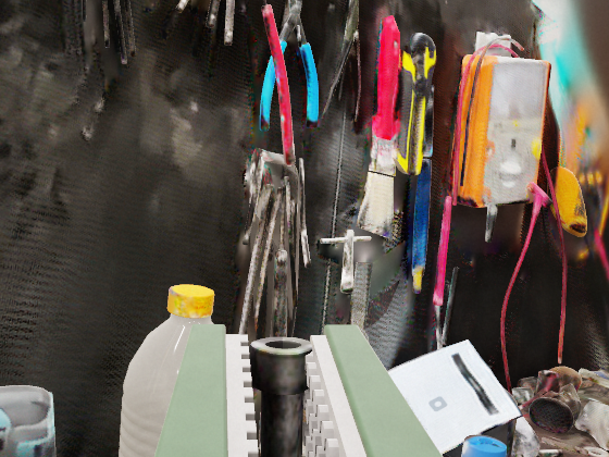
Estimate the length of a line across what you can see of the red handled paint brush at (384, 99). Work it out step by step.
Actual size ≈ 14.9 cm
Edges: (382, 172), (387, 15)
Size in pixels = √((387 - 382)² + (172 - 15)²) = 157 px
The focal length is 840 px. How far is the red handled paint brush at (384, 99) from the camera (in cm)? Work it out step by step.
Depth = focal length × actual size / size in pixels = 840 × 14.9 / 157 = 79.7 cm
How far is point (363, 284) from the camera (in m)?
0.82
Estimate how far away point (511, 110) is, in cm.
86.1
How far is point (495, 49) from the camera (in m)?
0.89
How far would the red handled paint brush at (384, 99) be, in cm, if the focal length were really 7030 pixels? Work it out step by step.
Depth = focal length × actual size / size in pixels = 7030 × 14.9 / 157 = 667.2 cm
